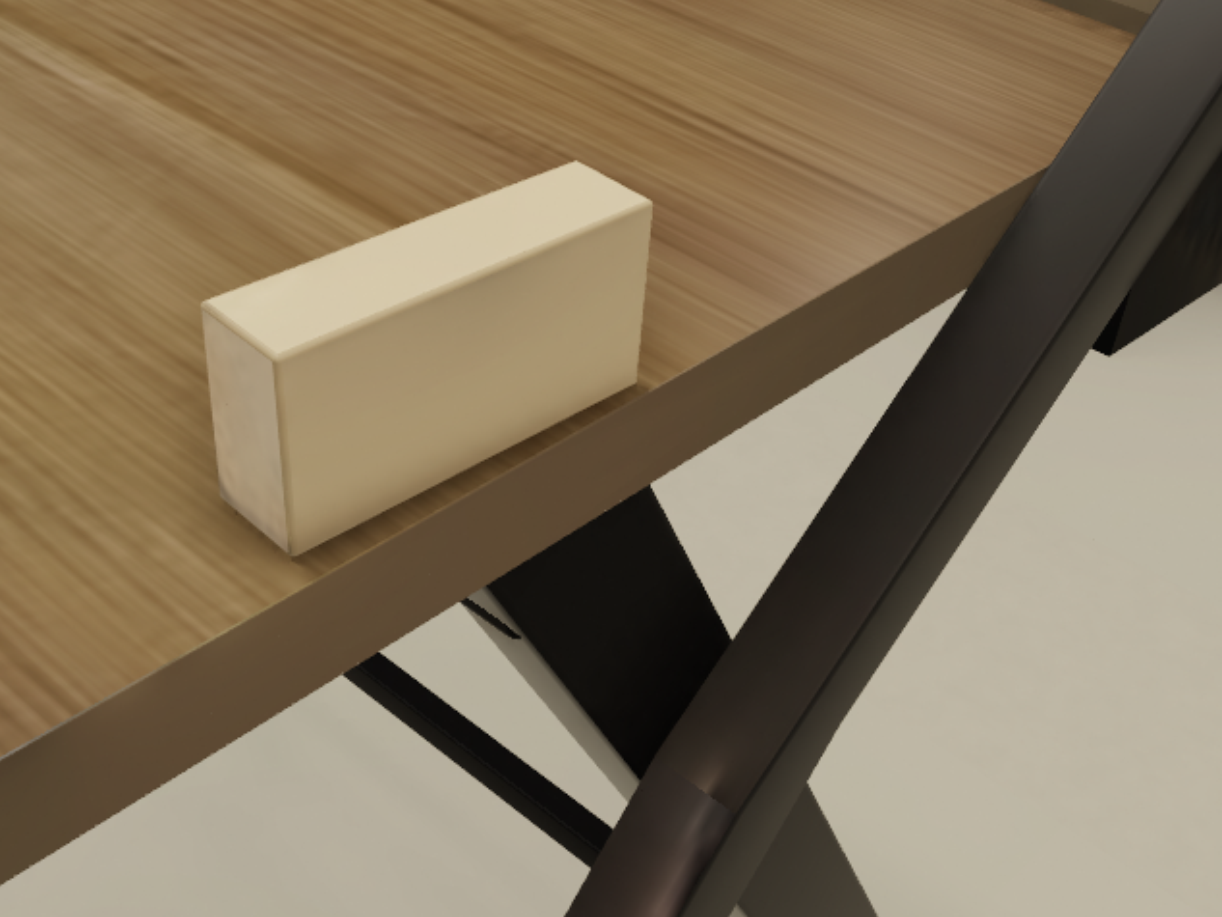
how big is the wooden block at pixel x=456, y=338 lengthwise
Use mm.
62

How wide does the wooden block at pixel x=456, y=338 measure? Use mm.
32

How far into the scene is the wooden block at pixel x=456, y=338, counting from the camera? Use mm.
202

